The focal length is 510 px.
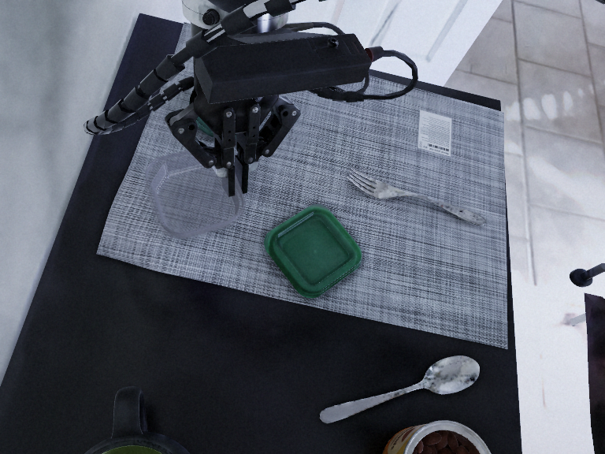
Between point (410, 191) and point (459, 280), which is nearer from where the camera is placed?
point (459, 280)

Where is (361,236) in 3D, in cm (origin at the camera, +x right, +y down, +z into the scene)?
(6.7, 1.0, 58.5)

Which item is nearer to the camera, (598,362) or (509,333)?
(509,333)

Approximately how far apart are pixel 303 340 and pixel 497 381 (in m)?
0.213

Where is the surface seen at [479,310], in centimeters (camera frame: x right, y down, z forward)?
(19.7, 9.3, 57.1)

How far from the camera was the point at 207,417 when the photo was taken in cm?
47.6

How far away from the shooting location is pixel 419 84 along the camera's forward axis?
70.3 centimetres

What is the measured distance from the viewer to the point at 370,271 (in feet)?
1.866

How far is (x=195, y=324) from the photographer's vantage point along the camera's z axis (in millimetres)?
509

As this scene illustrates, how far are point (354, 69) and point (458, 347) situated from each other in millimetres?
322

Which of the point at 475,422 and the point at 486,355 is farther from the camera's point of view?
the point at 486,355

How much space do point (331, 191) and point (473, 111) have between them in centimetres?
25.0

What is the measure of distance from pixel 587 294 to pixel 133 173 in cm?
63.6

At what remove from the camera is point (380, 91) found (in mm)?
681

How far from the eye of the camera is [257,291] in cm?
53.4

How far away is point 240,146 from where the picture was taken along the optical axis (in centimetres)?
52.6

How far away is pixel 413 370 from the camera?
0.533m
